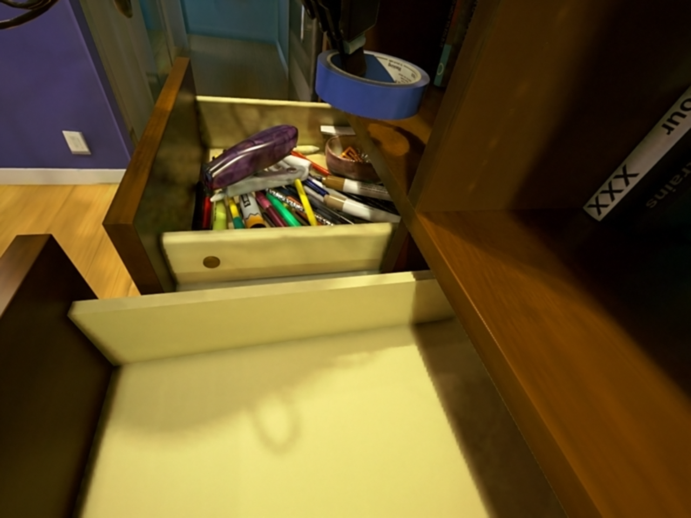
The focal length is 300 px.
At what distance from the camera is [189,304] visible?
0.20m

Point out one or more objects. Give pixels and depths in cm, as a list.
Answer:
- blue tape (404, 80): 28.0 cm
- wine red pen (273, 213): 35.2 cm
- book (646, 170): 21.5 cm
- thick marker (246, 205): 34.2 cm

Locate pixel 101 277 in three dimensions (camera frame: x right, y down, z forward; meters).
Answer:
(-1.124, 0.086, 1.381)

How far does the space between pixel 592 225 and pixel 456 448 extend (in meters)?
0.21

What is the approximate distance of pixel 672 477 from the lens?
119 mm

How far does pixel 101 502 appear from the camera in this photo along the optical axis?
0.580 feet

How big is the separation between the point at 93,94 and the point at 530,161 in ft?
6.71

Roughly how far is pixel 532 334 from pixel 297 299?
149mm

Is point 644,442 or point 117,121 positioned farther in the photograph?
point 117,121

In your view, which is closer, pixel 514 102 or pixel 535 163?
pixel 514 102

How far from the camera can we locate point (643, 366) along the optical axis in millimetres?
154

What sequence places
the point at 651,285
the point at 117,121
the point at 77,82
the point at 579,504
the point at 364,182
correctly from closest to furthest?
the point at 579,504 → the point at 651,285 → the point at 364,182 → the point at 77,82 → the point at 117,121

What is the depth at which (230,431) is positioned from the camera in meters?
0.21

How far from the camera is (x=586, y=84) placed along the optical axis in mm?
174

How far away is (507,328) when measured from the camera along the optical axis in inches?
6.20

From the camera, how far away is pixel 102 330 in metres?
0.20

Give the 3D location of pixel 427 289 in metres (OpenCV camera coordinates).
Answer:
(0.071, 0.026, 0.257)

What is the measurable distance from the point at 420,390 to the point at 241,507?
150mm
